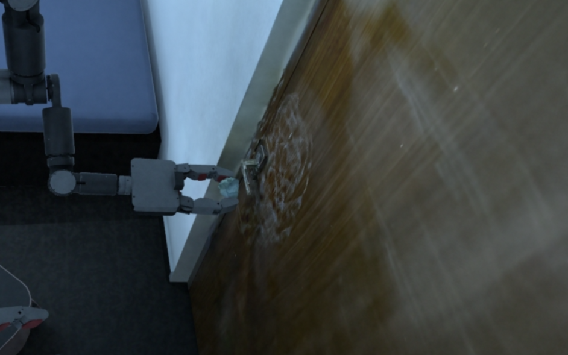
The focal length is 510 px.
[request] is the spot at pixel 86,232 closer than 5 m to the camera
[reply] yep
[request] is the spot at pixel 33,239 closer than 1 m to the camera
[reply] nope
[request] is the spot at pixel 59,351 closer than 0.96 m to the camera
[reply] nope
[request] is the spot at pixel 482,56 closer than 1 m to the camera
[reply] yep
[request] is the spot at pixel 532,254 closer than 0.4 m to the camera
[reply] nope
[request] is the spot at pixel 405,169 closer than 1.4 m to the camera
[reply] yep
